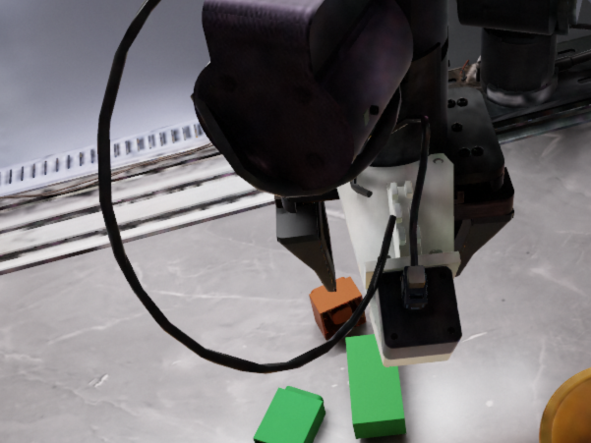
Of the surface at (x=351, y=187) and the long green toy brick near (x=377, y=387), the one sitting further away is the long green toy brick near (x=377, y=387).
Measured from the camera, the surface at (x=558, y=428) is 45 centimeters away.
The camera depth at the surface at (x=115, y=366) is 58 centimeters.
The camera's distance to the surface at (x=532, y=4) comes out to 56 centimeters.
The surface at (x=438, y=181) appears at a camera distance of 35 centimeters.
Seen from the camera, the surface at (x=282, y=404) lies at a depth of 52 centimeters.
